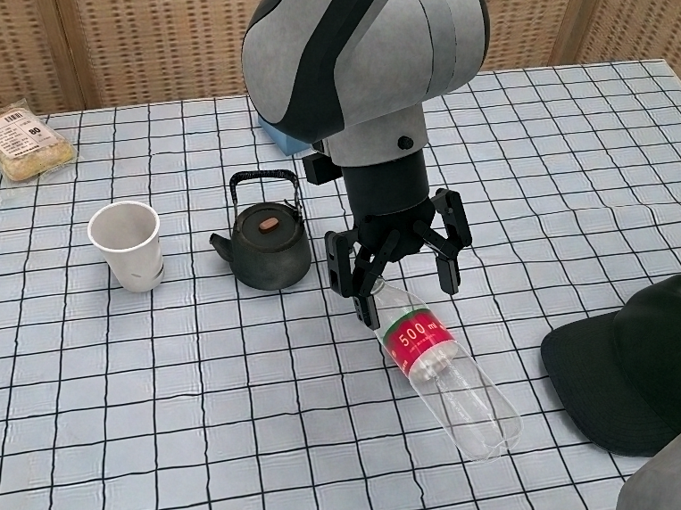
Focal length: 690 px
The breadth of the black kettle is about 10.8 cm.
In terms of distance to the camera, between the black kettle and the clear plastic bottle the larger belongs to the black kettle.
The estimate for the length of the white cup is 10.3 cm.
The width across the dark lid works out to 6.0 cm.
